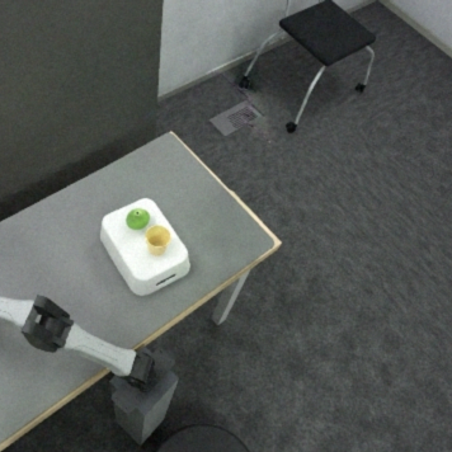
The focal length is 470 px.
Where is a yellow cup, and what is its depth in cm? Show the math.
Position in the image: (160, 240)
Edges: (150, 253), (162, 226)
Apparent span = √((162 - 150)² + (253 - 226)²) = 30 px
True span ≈ 8.9 cm
Distance = focal length × true span / apparent span = 470 × 8.9 / 30 = 139.4 cm
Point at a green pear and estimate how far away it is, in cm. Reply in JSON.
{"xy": [140, 215], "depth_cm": 139.2}
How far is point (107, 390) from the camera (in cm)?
205.8
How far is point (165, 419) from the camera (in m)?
2.037
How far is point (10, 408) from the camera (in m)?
1.252
